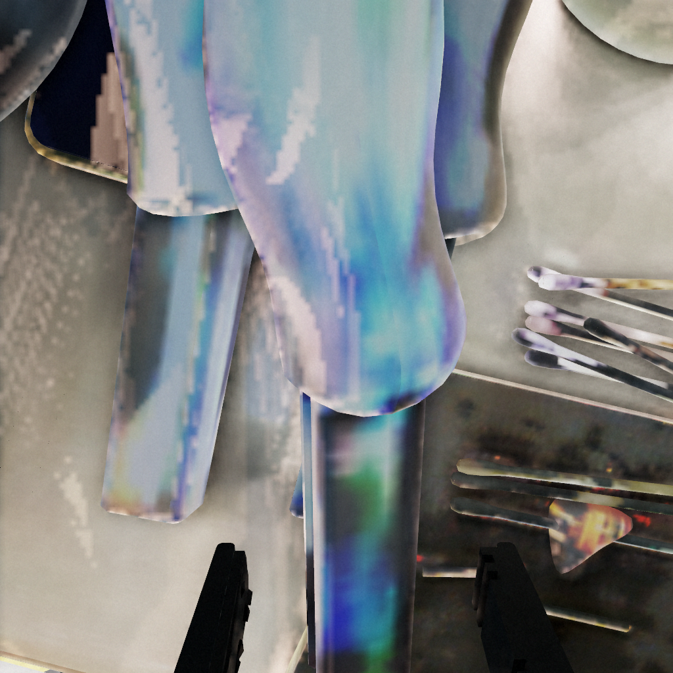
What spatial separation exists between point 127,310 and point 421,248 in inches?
2.71

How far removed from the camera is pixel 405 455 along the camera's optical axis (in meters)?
0.10

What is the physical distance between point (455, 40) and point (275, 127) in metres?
0.05

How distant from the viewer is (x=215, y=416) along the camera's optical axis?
0.446 ft

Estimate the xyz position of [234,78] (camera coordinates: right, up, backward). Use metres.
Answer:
(-0.015, 0.038, -0.082)

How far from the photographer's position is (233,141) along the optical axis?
8.8cm

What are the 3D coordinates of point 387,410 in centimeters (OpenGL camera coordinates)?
(0.9, -1.2, -9.3)

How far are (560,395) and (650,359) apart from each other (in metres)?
0.03

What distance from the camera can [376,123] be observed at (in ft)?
0.24

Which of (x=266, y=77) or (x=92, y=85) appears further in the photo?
(x=92, y=85)

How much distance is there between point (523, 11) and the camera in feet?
0.40

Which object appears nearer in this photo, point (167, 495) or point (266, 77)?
point (266, 77)

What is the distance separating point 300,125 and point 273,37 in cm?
1.2

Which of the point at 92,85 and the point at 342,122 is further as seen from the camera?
the point at 92,85

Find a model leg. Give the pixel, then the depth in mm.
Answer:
[288,79], 73 mm

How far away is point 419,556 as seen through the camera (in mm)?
150

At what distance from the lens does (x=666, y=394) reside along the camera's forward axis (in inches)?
5.85

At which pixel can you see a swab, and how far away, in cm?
[629,283], 14.6 cm

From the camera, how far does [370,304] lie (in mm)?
84
